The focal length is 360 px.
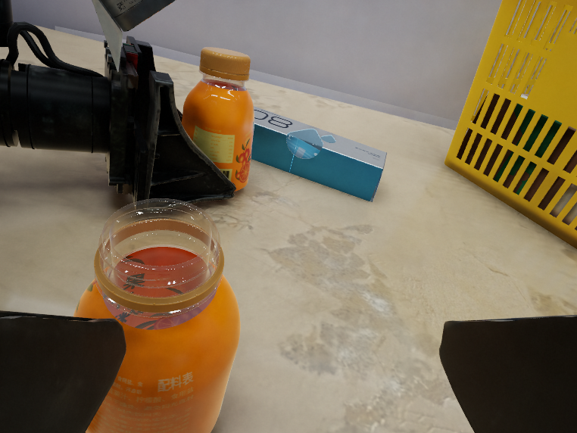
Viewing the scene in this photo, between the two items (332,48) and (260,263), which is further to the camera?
(332,48)

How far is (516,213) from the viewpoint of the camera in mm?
439

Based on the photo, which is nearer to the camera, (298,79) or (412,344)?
(412,344)

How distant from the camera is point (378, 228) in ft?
1.15

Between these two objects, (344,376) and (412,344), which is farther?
(412,344)

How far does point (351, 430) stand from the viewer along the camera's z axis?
0.632 feet

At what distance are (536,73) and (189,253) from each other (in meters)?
0.59

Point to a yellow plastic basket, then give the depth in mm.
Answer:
(557, 105), 378 mm

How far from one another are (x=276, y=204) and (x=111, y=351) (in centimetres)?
26.2

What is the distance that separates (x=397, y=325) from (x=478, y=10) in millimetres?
559

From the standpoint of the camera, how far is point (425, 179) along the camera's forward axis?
46.2cm

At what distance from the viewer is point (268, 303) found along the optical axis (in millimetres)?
249

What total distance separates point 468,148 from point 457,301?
0.26m

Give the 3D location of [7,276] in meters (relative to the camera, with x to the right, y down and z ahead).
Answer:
(-0.174, 0.037, 0.222)

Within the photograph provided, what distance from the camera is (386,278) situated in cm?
29.5

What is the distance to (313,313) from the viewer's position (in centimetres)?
25.0

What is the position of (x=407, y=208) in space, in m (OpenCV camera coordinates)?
(0.130, -0.009, 0.392)

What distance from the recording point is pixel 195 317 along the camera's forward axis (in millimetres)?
121
